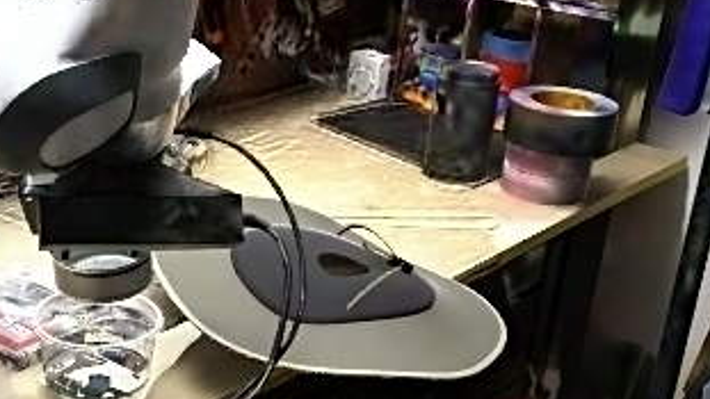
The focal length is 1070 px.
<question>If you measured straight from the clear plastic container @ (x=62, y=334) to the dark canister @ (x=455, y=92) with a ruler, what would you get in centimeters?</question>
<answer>~69.2 cm</answer>
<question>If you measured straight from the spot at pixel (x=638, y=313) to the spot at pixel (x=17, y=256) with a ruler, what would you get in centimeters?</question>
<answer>~108.3 cm</answer>
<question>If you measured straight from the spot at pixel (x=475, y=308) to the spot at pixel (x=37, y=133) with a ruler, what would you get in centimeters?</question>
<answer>~64.8 cm</answer>
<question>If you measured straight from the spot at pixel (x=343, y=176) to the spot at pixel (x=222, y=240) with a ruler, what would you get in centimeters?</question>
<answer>~77.3 cm</answer>
